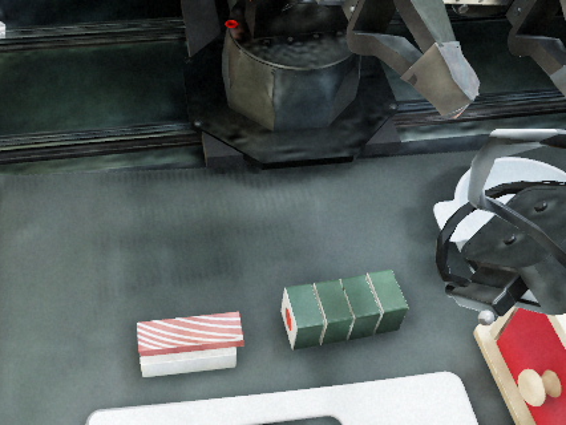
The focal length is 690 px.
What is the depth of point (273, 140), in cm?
64.5
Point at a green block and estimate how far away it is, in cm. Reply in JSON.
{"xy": [335, 332], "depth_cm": 53.0}
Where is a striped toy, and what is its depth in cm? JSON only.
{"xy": [173, 335], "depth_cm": 50.9}
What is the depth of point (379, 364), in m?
0.54
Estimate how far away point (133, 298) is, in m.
0.57
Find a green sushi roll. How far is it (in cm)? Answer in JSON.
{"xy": [358, 291], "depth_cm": 53.3}
